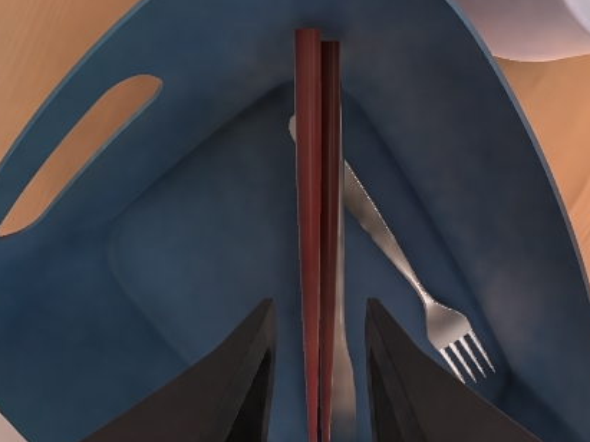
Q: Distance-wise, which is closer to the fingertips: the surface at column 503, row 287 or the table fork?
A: Nearer: the surface at column 503, row 287
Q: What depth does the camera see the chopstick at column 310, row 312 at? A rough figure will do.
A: Approximately 0.12 m.
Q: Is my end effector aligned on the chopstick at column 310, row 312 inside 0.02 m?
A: Yes
